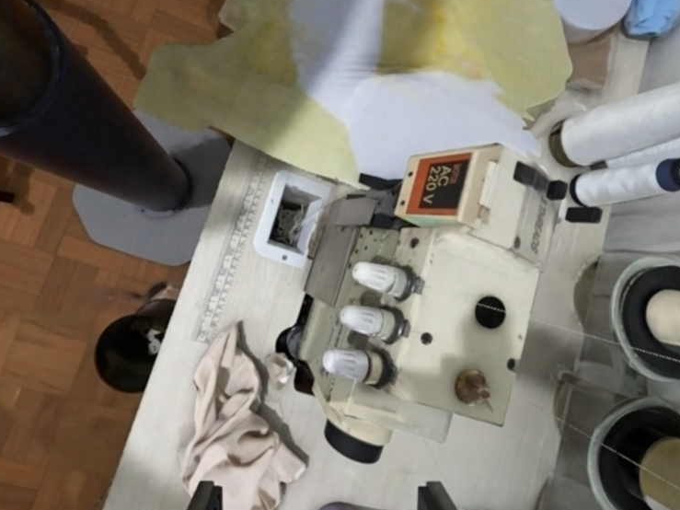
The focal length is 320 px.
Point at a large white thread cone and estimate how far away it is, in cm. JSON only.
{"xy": [573, 134], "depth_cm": 42.6}
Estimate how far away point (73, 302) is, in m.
1.05
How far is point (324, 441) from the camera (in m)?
0.39
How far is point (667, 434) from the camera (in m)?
0.32
